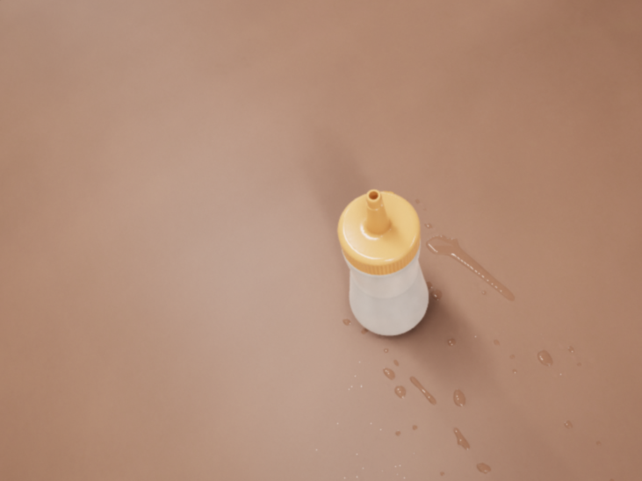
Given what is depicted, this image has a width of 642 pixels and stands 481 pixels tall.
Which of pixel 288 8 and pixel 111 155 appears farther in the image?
pixel 288 8

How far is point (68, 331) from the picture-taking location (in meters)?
0.50

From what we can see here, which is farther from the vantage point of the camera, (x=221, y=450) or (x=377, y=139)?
(x=377, y=139)

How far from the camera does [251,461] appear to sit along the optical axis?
424mm

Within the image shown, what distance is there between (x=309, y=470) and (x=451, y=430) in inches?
4.79

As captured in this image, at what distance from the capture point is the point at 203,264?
50.8 cm

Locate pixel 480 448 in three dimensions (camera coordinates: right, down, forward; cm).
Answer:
(12.8, 16.6, 39.9)

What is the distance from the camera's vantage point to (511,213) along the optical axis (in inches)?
18.68

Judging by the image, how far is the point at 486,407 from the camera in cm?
41.0

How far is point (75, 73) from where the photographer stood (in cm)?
65.2

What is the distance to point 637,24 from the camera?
0.54 m

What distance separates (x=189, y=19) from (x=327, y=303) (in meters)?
0.43

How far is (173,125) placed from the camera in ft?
1.93

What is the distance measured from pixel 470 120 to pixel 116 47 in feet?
1.51

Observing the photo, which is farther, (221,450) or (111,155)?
(111,155)

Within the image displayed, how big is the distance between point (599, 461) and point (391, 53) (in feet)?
1.48

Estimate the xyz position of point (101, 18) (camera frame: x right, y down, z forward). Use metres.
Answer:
(-0.299, -0.302, 0.687)
